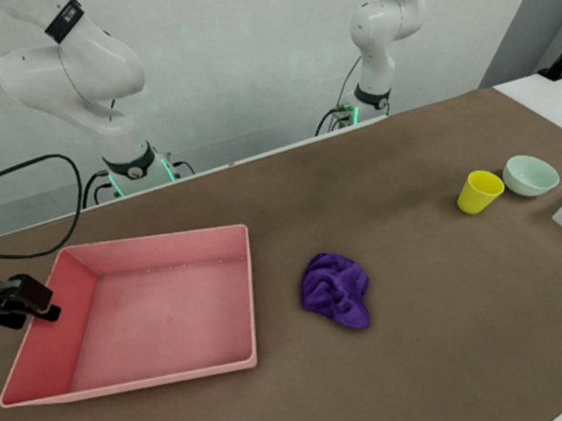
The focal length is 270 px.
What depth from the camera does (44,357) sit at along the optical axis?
435 mm

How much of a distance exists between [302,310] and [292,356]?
0.08 m

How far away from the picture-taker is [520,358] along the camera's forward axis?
0.41m

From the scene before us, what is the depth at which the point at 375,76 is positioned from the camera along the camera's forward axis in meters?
0.90

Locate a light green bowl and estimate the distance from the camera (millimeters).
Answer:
(530, 174), 668 millimeters

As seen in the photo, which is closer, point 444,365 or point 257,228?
point 444,365

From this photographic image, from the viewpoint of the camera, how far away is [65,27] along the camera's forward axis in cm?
57.2

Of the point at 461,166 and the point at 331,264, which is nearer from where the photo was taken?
the point at 331,264

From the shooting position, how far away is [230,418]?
1.340 feet

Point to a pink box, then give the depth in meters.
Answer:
[101,294], 0.558 meters

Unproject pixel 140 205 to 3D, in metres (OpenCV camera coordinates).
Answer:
(-0.332, -0.009, 0.711)

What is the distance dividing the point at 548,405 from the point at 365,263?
0.37m

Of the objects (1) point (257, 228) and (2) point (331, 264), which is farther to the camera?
(1) point (257, 228)

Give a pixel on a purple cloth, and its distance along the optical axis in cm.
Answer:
[340,276], 48.0 cm

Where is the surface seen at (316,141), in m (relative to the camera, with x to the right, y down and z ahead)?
(0.113, -0.203, 0.829)

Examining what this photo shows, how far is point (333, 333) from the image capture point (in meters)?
0.47

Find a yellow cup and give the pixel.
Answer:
[471, 201]

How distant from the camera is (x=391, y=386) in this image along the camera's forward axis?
409 mm

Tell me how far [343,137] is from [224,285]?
22.07 inches

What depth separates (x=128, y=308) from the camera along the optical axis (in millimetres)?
535

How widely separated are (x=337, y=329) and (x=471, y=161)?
0.62 m
